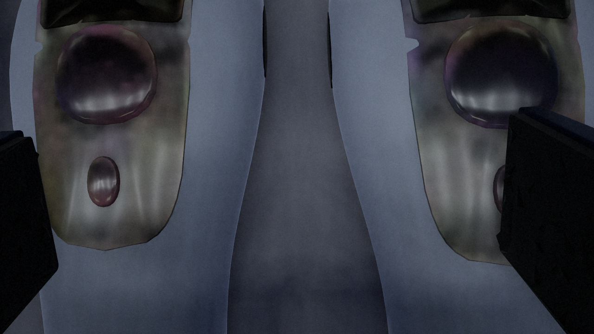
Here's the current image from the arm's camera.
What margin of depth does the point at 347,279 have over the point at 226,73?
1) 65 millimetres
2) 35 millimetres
2
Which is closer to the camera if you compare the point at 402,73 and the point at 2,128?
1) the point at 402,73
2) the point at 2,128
1
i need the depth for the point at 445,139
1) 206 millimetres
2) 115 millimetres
2
